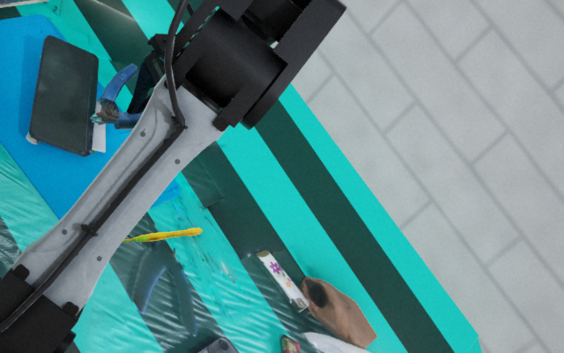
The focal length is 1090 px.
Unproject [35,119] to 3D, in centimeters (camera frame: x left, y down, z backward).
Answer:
(26.7, -6.2, -118.2)

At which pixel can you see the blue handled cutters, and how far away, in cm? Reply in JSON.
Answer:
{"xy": [114, 86], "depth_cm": 121.8}

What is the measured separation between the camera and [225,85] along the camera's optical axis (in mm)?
832

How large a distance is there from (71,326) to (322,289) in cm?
49.6

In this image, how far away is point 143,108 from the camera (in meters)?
1.219

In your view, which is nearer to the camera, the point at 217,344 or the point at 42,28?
the point at 217,344

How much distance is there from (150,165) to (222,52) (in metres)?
0.102

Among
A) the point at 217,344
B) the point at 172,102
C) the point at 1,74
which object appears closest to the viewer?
the point at 172,102

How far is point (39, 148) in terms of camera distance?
1.192 metres

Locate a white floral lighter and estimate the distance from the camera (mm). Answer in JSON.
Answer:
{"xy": [300, 301], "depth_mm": 1288}

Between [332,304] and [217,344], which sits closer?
[217,344]

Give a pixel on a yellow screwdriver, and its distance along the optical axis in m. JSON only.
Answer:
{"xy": [165, 236], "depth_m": 1.216}

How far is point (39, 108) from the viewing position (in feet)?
3.916

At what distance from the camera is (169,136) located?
835 mm

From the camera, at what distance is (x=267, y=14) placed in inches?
34.18

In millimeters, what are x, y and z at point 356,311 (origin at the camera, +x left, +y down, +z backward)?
(-89, 161, -1312)

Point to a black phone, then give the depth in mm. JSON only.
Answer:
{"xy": [60, 69], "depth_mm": 1249}

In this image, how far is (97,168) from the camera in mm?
1228

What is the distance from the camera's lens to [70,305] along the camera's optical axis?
33.31 inches

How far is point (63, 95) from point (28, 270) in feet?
1.397

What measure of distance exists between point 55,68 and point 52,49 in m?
0.026
